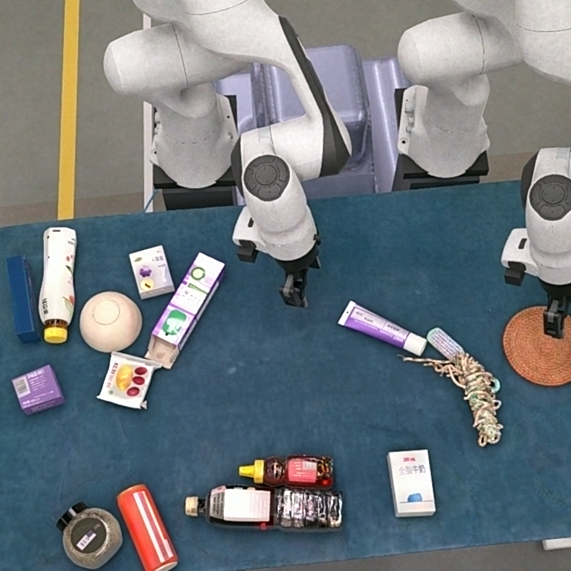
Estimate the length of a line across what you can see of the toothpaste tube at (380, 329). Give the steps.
Actual size ~ 12.9 cm
Edge pixels: (345, 312), (405, 342)
Size in the image = sqrt((405 - 345)**2 + (342 - 312)**2) = 67 px
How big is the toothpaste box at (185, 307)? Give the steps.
Actual size ~ 22.1 cm
Edge pixels: (154, 361), (214, 259)
Size in the image = sqrt((214 - 154)**2 + (361 - 259)**2) = 118 px
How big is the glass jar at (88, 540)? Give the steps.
Actual size ~ 9.7 cm
Edge pixels: (70, 559), (113, 516)
Size in the image = sqrt((113 - 70)**2 + (559 - 516)**2) = 61 px
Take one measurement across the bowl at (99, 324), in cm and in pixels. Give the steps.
Actual size ~ 11.4 cm
Edge pixels: (80, 322), (142, 322)
Size in the image = 142 - 80 = 62 px
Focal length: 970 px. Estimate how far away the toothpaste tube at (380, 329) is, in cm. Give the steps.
Distance = focal length * actual size / size in the image = 970 * 12.9 / 67 = 186.8 cm
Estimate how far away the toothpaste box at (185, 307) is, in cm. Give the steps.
Distance = focal length * actual size / size in the image = 970 * 22.1 / 118 = 181.7 cm
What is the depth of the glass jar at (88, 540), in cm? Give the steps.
Distance = focal length * actual size / size in the image = 970 * 9.7 / 61 = 154.2 cm
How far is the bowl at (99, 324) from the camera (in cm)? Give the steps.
Distance = focal length * actual size / size in the image = 970 * 11.4 / 62 = 178.4 cm
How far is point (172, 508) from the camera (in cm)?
170.2
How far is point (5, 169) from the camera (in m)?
2.80
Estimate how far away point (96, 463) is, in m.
1.73
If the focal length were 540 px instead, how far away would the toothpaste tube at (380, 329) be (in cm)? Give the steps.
Distance = focal length * actual size / size in the image = 540 * 12.9 / 67 = 104.0 cm
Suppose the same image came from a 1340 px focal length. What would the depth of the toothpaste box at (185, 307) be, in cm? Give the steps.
Distance = focal length * actual size / size in the image = 1340 * 22.1 / 118 = 251.0 cm
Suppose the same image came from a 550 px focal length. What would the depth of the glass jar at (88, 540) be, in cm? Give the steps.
Distance = focal length * actual size / size in the image = 550 * 9.7 / 61 = 87.5 cm
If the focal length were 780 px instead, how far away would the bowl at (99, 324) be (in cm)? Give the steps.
Distance = focal length * actual size / size in the image = 780 * 11.4 / 62 = 143.4 cm
